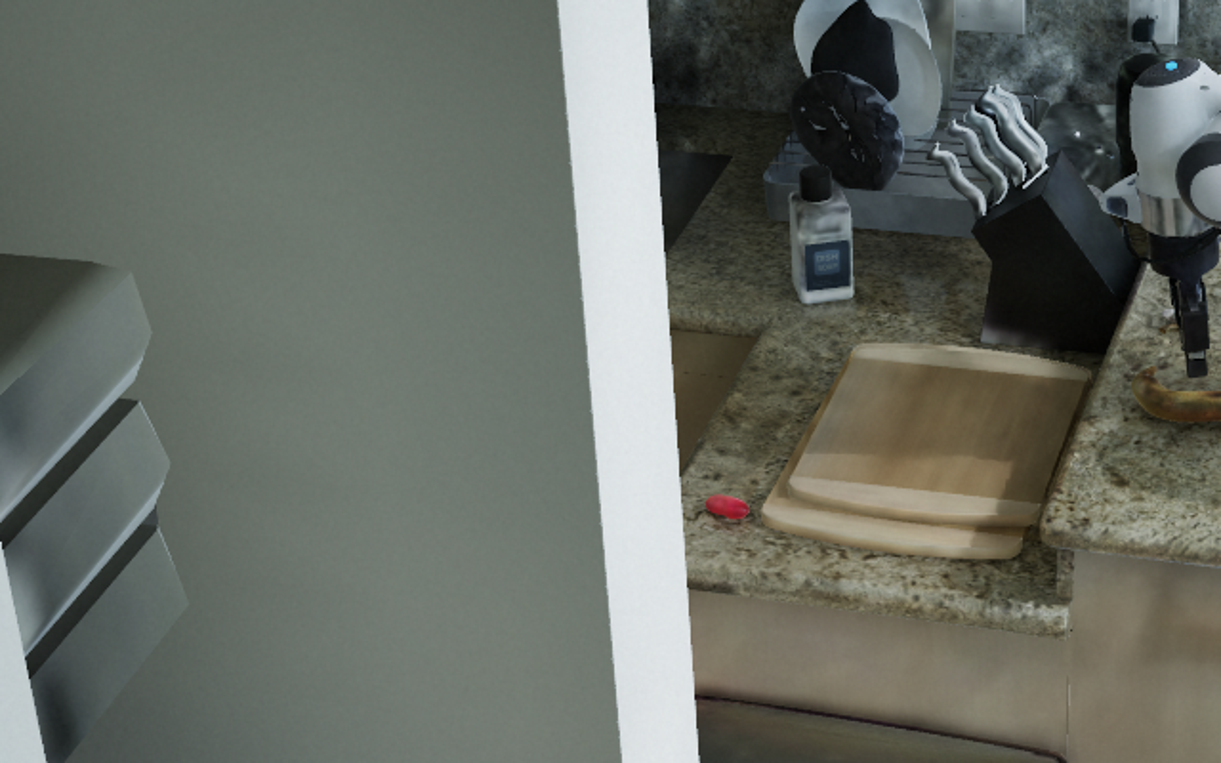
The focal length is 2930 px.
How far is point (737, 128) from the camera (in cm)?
428.0
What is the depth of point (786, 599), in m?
3.264
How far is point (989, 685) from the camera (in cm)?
326.7
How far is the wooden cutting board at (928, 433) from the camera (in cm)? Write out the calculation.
True span ~ 29.2 cm
Opposite edges: (820, 418), (1062, 453)
Span in the image = sqrt((1062 - 820)**2 + (453 - 418)**2) = 245 px
Distance = focal length * true span / span in the image = 2930 * 29.2 / 245 = 349.2 cm
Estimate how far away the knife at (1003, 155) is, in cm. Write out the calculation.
True span ~ 12.3 cm
Opposite edges: (968, 108), (1025, 184)
Span in the image = sqrt((1025 - 968)**2 + (184 - 108)**2) = 95 px
Distance = focal length * true span / span in the image = 2930 * 12.3 / 95 = 379.4 cm
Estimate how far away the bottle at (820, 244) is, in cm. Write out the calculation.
True span ~ 7.9 cm
Opposite edges: (792, 246), (852, 243)
Span in the image = sqrt((852 - 792)**2 + (246 - 243)**2) = 60 px
Distance = focal length * true span / span in the image = 2930 * 7.9 / 60 = 385.8 cm
